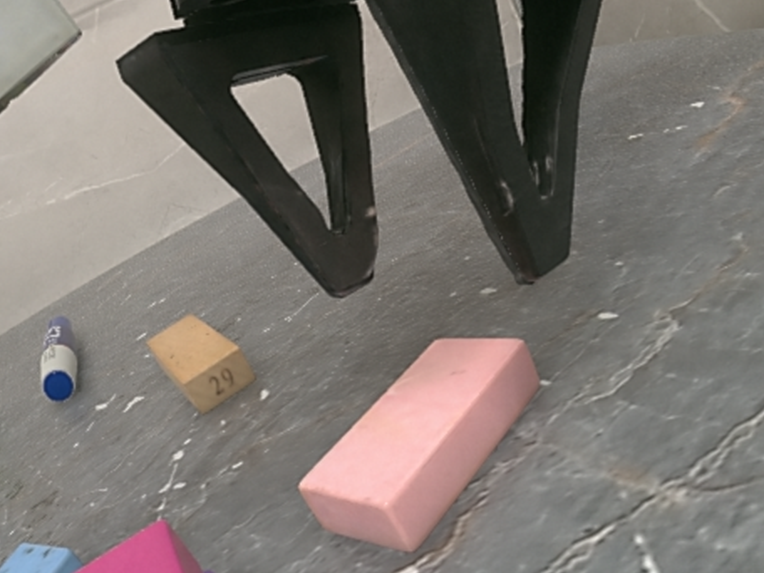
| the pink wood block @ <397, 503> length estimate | 64 mm. |
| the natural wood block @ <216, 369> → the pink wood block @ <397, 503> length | 129 mm. |
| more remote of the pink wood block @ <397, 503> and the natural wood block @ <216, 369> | The natural wood block. |
